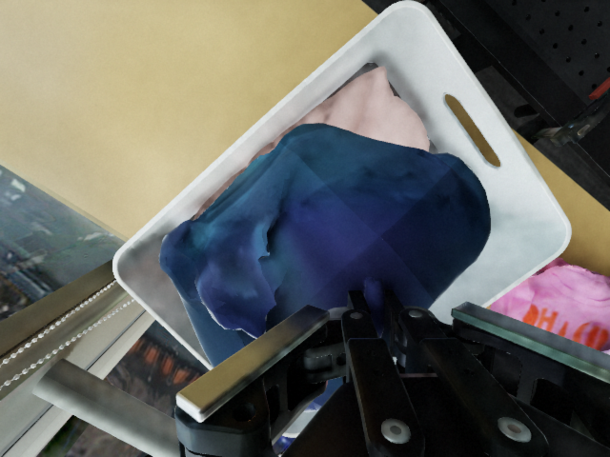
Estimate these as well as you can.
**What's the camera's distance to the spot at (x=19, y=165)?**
0.446 m

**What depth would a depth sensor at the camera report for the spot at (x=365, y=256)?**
0.146 m

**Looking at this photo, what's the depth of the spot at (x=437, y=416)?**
0.078 m

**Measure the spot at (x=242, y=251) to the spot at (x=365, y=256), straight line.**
0.061 m

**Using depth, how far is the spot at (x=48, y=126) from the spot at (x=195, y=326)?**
0.426 m

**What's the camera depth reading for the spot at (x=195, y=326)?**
0.189 m

